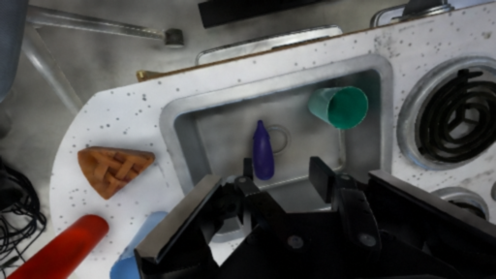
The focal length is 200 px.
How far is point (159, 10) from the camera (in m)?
0.643
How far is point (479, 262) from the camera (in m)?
0.070
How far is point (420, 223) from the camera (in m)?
0.091
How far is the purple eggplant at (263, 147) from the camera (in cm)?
28.1
